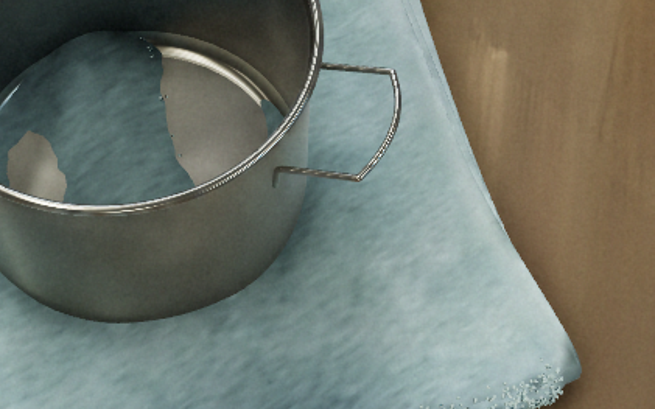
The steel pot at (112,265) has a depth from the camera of 27.3 centimetres.
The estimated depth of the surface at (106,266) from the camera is 27.4 centimetres.
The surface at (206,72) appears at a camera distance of 34.5 centimetres.
